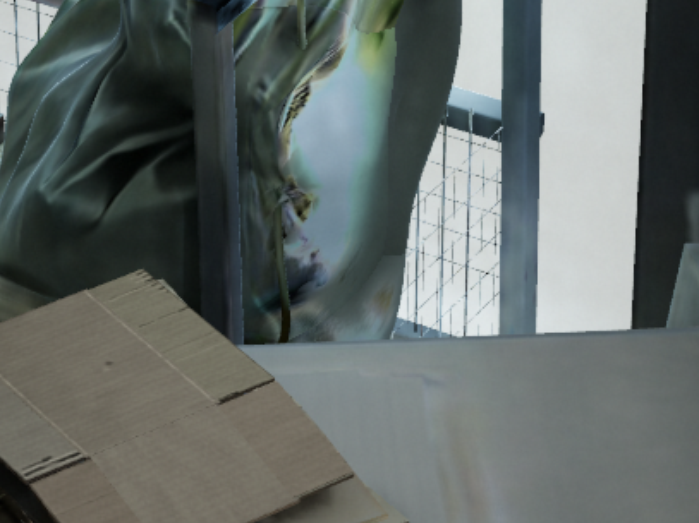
quick q: the spot at <351, 84> under 730 centimetres from the cam? Reply YES or NO.
YES
distance the grey wire mesh rack at <519, 292> and the flattened brown cardboard box at <66, 357>
Measure in centimetres. Say it as you would aloud.
Eighty-nine centimetres
Give the depth of the grey wire mesh rack at <519, 292> relative to the camera. Measure in centimetres. Say it as you would aloud.
Three hundred fifty-one centimetres
Range to the spot at <42, 299>? Measure in centimetres. Say it as you would aloud.
Three hundred seventeen centimetres
